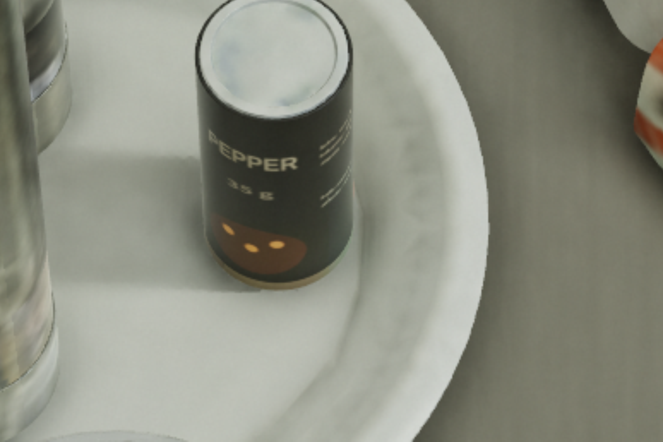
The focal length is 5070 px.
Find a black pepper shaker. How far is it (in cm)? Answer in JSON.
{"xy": [261, 175], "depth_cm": 129.9}
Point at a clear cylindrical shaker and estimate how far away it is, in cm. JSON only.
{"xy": [7, 381], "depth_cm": 130.4}
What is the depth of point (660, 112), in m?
1.359
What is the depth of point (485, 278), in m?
1.357
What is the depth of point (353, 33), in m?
1.378
